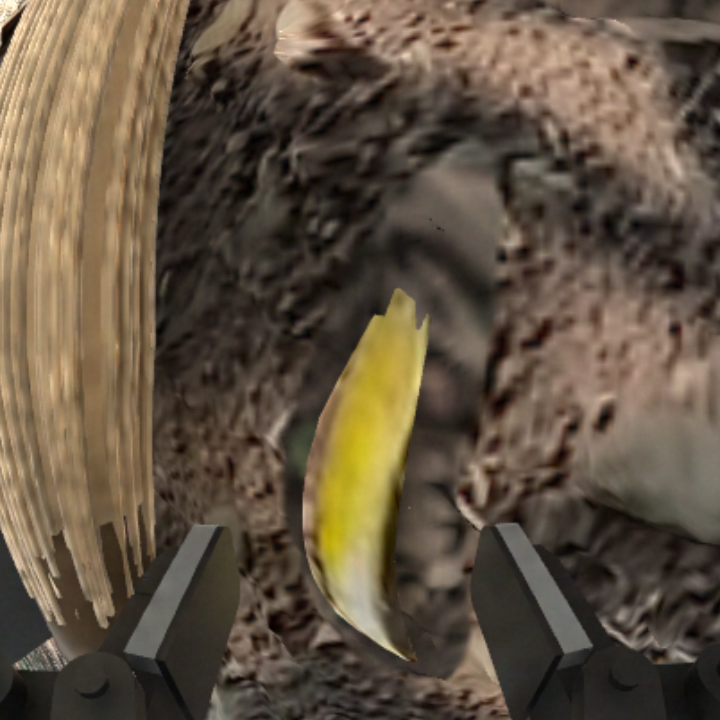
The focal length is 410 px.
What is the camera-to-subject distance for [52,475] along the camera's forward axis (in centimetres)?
6.7

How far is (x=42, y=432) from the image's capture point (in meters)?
0.066

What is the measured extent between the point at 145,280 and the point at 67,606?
0.085 meters

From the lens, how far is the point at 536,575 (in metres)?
0.059

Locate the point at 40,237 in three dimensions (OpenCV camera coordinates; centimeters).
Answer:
(-6.2, -2.6, 6.2)

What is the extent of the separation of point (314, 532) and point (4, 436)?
0.083 metres

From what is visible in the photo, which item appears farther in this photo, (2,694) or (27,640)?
(27,640)

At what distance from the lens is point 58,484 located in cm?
6.7

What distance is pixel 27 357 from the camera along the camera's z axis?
63 millimetres

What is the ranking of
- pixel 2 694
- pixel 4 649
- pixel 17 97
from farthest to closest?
pixel 4 649, pixel 17 97, pixel 2 694

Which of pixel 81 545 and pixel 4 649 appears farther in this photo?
pixel 4 649

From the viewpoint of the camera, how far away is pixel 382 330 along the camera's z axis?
0.103 metres

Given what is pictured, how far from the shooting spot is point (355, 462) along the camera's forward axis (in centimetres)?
9.9

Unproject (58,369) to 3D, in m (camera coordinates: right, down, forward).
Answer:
(-0.058, 0.000, 0.064)

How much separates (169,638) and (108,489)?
0.046 m

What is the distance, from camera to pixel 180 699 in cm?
4.2

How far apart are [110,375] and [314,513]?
0.208 feet
